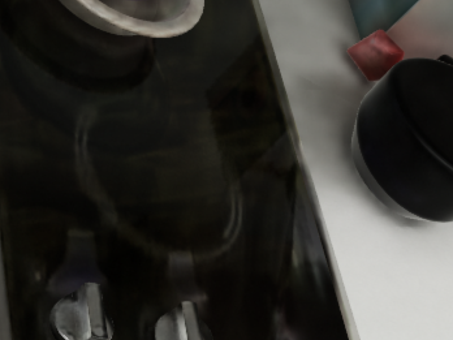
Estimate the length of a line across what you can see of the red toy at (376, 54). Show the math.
True size ≈ 4.0 cm
Edges: (359, 67), (394, 41)
Apparent size = √((394 − 359)² + (67 − 41)²) = 44 px
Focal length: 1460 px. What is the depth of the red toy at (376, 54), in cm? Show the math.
Depth = focal length × true size / apparent size = 1460 × 4.0 / 44 = 132.7 cm
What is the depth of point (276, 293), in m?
1.055
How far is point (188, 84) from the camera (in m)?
1.153
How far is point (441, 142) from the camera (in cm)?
117.6
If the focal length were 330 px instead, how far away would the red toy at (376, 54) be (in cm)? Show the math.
Depth = focal length × true size / apparent size = 330 × 4.0 / 44 = 30.0 cm
